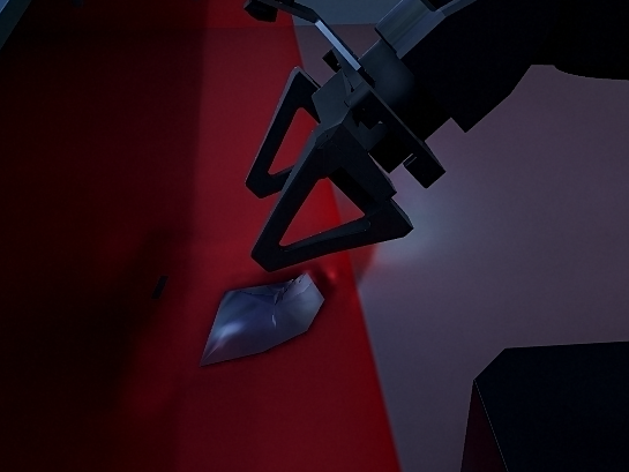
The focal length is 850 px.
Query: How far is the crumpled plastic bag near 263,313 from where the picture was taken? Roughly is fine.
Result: approximately 5 ft
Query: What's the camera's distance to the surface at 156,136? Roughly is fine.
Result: approximately 8 ft
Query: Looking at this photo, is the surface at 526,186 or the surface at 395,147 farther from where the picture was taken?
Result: the surface at 526,186
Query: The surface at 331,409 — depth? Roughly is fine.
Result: approximately 5 ft
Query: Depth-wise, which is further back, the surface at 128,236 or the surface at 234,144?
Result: the surface at 234,144
